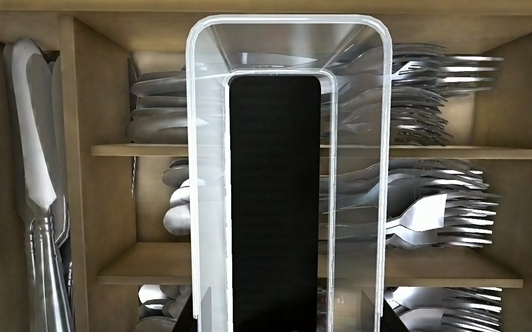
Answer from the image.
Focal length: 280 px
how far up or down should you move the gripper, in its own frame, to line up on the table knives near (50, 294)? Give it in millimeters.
25 mm down

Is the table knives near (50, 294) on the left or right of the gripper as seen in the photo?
left

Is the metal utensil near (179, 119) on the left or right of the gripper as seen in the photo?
left

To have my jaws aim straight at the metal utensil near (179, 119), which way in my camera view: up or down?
up

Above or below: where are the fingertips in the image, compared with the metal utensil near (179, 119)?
below

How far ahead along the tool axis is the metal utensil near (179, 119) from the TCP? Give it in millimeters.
57 mm

